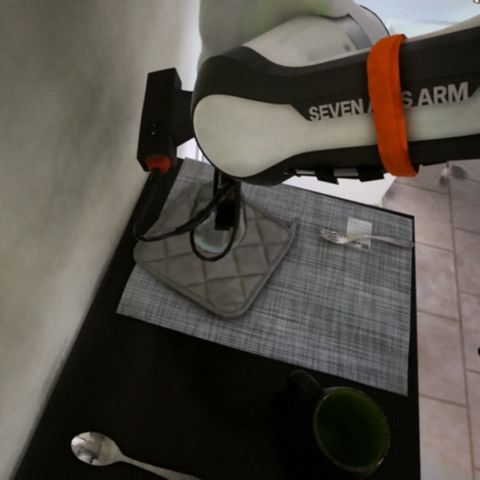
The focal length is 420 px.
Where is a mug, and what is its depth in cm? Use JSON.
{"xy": [341, 445], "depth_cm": 55.6}
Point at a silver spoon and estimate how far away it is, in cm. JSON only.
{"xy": [90, 450], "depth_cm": 51.9}
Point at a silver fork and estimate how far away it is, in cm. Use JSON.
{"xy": [347, 239], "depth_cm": 73.8}
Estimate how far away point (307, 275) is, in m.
0.694
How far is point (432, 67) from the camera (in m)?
0.192
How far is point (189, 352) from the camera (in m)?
0.603
